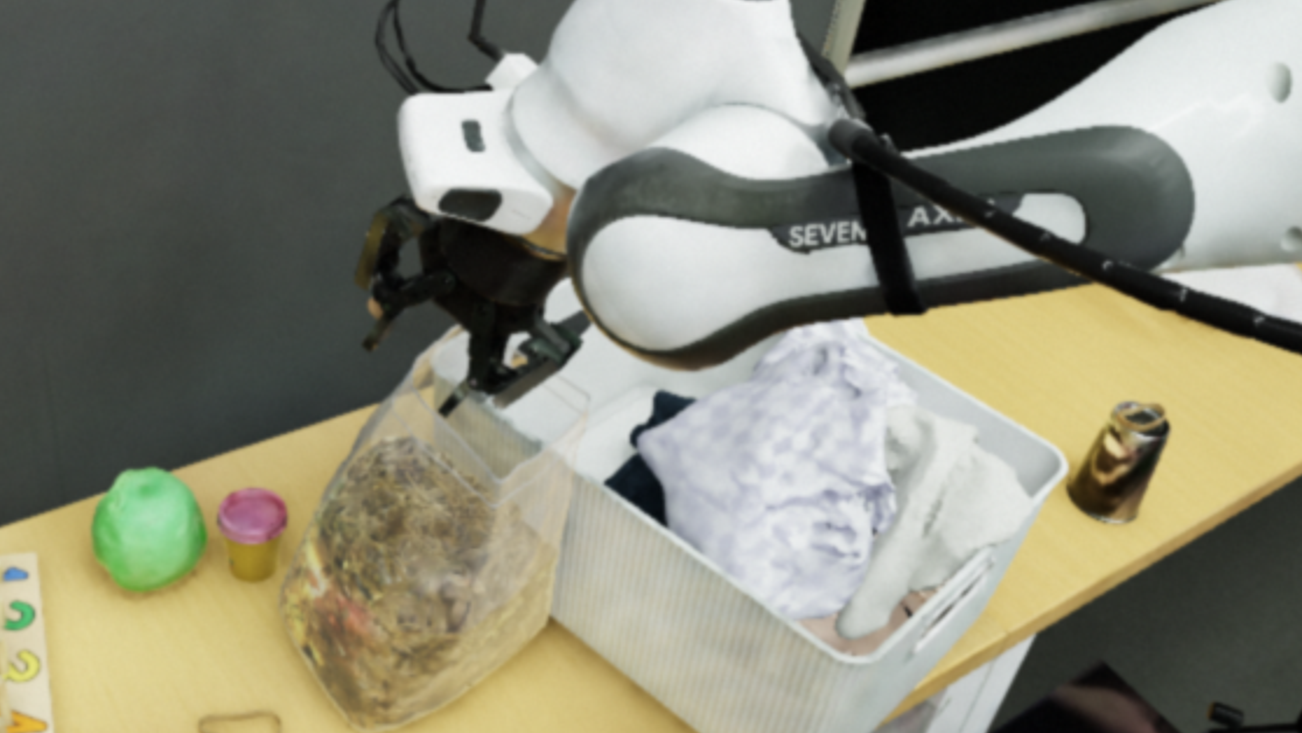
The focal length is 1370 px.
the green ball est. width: 78 mm
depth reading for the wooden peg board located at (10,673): 890 mm
